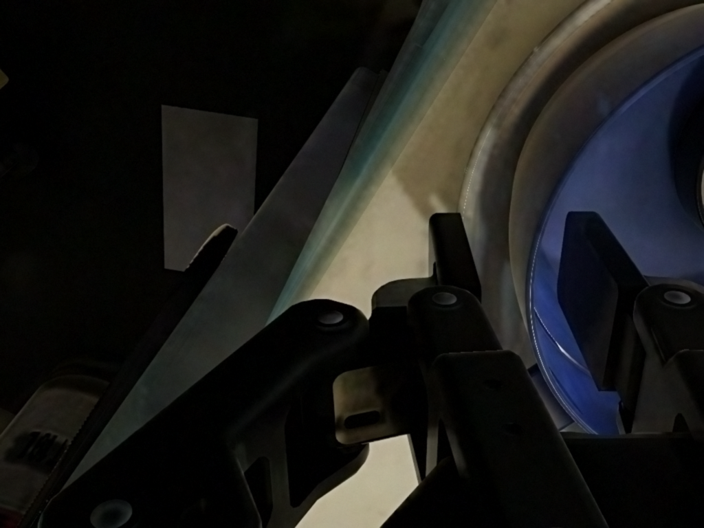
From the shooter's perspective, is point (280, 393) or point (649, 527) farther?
point (280, 393)

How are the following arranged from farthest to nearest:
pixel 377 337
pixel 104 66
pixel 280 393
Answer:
pixel 104 66, pixel 377 337, pixel 280 393

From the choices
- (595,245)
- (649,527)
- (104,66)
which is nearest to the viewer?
(649,527)

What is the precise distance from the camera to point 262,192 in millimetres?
1298

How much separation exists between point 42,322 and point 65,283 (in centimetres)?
11.0

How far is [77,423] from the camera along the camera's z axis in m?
1.335

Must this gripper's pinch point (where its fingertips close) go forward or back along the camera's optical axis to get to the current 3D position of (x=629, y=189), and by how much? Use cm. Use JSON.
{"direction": "forward", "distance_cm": 3.1}

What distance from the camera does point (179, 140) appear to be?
127.2 cm

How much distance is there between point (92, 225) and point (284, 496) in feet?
4.392

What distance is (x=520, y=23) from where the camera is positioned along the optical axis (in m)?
0.204

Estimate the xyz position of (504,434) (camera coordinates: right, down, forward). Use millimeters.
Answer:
(17, 19, 90)

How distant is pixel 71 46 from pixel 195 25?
0.205 m

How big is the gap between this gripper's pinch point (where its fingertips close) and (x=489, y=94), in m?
0.059

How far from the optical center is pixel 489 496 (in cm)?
8.2

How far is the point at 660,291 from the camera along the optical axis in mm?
129

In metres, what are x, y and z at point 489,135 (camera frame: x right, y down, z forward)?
(0.029, -0.027, 0.168)

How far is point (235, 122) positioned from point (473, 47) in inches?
42.08

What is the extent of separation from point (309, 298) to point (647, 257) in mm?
102

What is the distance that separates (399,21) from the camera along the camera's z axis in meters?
1.138

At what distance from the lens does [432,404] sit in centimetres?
10.9

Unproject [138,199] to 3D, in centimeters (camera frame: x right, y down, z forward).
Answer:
(-35.8, -10.8, 133.7)

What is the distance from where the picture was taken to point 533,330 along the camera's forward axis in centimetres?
16.7

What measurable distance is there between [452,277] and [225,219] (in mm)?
1214

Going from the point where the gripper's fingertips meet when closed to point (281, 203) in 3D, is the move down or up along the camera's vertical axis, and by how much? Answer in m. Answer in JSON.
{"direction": "up", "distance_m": 0.050}

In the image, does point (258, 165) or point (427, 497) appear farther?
point (258, 165)

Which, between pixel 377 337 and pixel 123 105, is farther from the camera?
pixel 123 105

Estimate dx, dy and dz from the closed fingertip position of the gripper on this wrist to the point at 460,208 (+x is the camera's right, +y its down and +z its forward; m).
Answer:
(-0.010, -0.010, 0.004)
